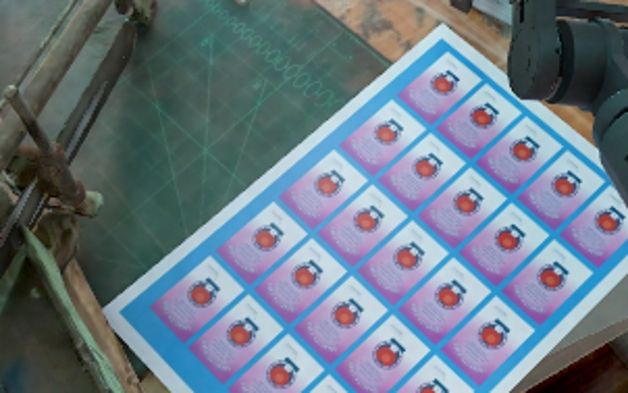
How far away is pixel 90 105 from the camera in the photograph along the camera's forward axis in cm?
118.9

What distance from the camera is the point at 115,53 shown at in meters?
1.22

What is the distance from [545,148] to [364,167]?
7.47 inches

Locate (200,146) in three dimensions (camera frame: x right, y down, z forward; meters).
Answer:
(-0.119, -0.052, 1.222)

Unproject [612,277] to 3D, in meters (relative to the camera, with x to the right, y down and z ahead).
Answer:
(0.294, 0.080, 1.116)

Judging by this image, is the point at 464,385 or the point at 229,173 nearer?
the point at 464,385

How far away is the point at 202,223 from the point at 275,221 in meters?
0.07

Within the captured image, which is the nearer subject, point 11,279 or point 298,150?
point 11,279

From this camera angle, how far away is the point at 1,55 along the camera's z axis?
1.29m

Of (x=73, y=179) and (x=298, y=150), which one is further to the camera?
(x=298, y=150)

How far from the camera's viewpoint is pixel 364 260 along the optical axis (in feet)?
3.76

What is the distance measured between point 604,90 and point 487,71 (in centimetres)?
33.6

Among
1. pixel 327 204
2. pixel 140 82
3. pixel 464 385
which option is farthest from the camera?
pixel 140 82

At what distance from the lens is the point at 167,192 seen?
47.28 inches

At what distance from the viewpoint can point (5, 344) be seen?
1.05 meters

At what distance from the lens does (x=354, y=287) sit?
113.5 centimetres

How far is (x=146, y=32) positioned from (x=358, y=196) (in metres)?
0.32

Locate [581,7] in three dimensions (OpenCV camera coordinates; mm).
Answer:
(217, -154, 924)

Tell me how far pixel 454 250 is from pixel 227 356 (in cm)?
24.6

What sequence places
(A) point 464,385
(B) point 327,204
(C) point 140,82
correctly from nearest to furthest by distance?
(A) point 464,385 → (B) point 327,204 → (C) point 140,82

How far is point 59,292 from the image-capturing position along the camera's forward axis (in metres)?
1.03

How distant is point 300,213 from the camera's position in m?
1.18

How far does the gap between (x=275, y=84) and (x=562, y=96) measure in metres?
0.42
